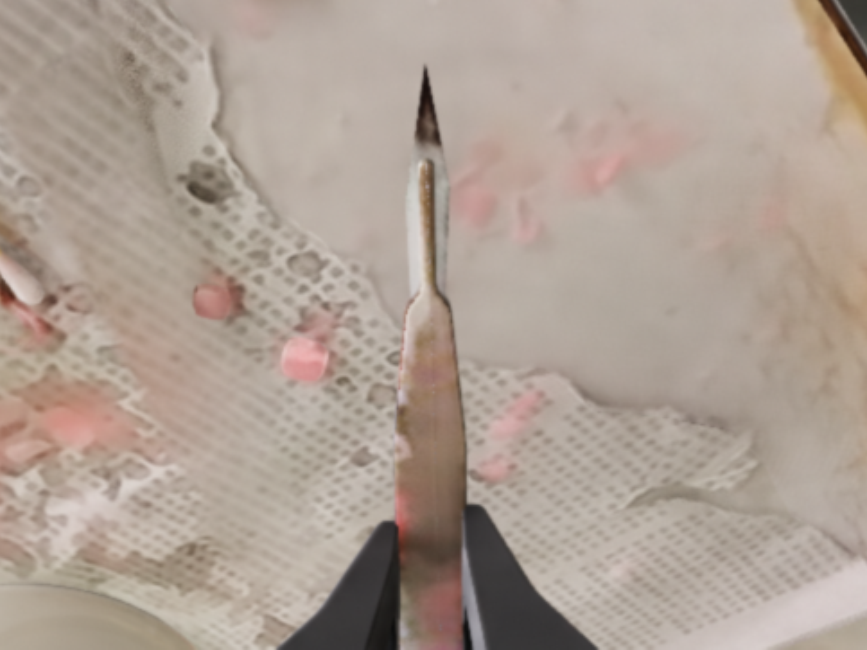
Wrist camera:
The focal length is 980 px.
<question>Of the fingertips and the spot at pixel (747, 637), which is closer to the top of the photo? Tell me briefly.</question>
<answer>The fingertips are nearer the top of the photo than the spot at pixel (747, 637).</answer>
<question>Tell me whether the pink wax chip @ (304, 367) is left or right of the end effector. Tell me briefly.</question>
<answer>The answer is left.</answer>
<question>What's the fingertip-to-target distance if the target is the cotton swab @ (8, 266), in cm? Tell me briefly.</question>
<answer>9.6 cm, roughly.</answer>
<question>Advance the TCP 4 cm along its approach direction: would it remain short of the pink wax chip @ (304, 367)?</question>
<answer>Yep.</answer>
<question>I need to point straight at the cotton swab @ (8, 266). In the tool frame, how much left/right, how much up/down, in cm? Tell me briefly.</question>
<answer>You'd move 8.0 cm to the left and 2.6 cm up.</answer>
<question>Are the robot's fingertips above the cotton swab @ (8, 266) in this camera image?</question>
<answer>Nope.</answer>
